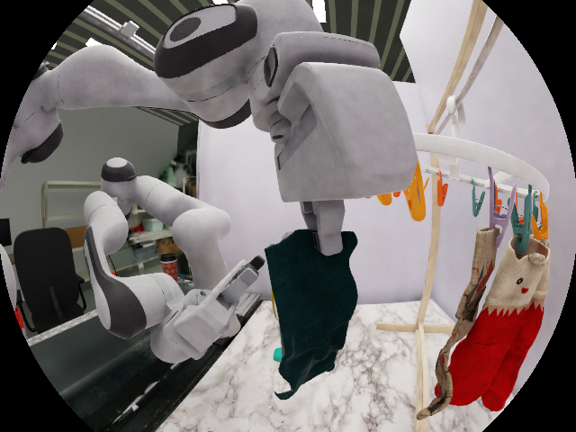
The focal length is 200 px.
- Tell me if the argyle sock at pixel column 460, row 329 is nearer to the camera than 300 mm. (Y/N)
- Y
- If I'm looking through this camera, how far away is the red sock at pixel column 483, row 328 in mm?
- 122 mm
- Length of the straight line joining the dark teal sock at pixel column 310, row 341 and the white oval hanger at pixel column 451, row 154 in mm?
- 228 mm
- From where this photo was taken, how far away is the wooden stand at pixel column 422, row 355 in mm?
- 311 mm
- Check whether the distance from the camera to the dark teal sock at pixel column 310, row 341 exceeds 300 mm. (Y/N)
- N
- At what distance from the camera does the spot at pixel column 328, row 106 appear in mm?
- 70 mm
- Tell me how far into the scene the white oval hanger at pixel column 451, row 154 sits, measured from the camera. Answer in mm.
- 123 mm
